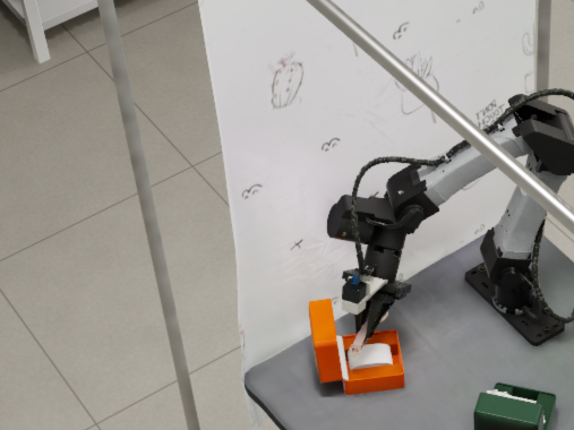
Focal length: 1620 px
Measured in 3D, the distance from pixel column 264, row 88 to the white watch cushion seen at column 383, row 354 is 56 centimetres.
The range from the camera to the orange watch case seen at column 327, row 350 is 261 centimetres.
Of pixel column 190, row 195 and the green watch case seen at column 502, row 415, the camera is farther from pixel column 190, row 195.
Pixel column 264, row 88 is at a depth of 238 centimetres.
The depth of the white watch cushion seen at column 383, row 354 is 270 centimetres.
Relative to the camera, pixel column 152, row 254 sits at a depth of 259 centimetres.
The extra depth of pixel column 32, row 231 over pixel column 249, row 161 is 165 centimetres.
